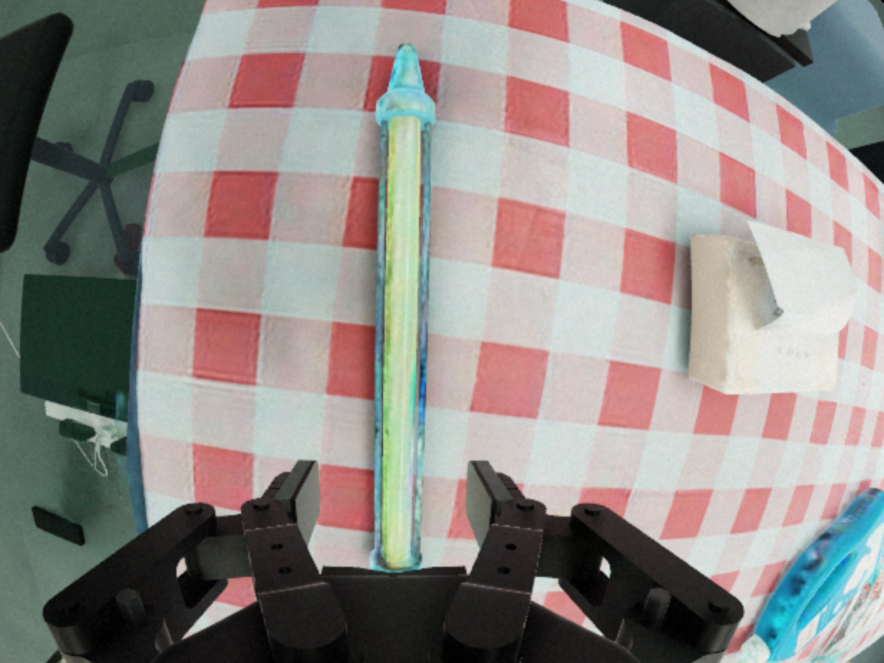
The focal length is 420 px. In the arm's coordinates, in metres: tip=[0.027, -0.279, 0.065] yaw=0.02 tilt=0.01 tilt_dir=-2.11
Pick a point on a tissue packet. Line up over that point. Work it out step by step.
Tissue packet: pixel (811, 363)
Spot straight below the gripper: (393, 442)
Error right in the image ≈ 0.280 m
Error up in the image ≈ 0.044 m
Image right, in the arm's axes = (cos(yaw), sin(yaw)) = (cos(0.02), sin(0.02)) = (1.000, 0.020)
Image up, in the arm's axes = (-sin(yaw), cos(yaw)) = (-0.020, 1.000)
Move = error right · image right + error up · image up = 0.280 · (1.000, 0.020) + 0.044 · (-0.020, 1.000) = (0.279, 0.050) m
Target = tip + move = (0.027, -0.279) + (0.279, 0.050) = (0.306, -0.229) m
Distance to move = √(0.279² + 0.050²) = 0.283 m
Already lined up (within 0.02 m)? 0.283 ≥ 0.02, so no
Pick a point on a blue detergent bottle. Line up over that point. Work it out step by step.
Blue detergent bottle: pixel (794, 617)
Spot straight below the gripper: (393, 442)
Error right in the image ≈ 0.381 m
Error up in the image ≈ -0.198 m
Image right, in the arm's axes = (cos(yaw), sin(yaw)) = (cos(0.02), sin(0.02)) = (1.000, 0.020)
Image up, in the arm's axes = (-sin(yaw), cos(yaw)) = (-0.020, 1.000)
Move = error right · image right + error up · image up = 0.381 · (1.000, 0.020) + (-0.198) · (-0.020, 1.000) = (0.385, -0.190) m
Target = tip + move = (0.027, -0.279) + (0.385, -0.190) = (0.412, -0.469) m
Distance to move = √(0.385² + (-0.190)²) = 0.429 m
Already lined up (within 0.02 m)? 0.429 ≥ 0.02, so no
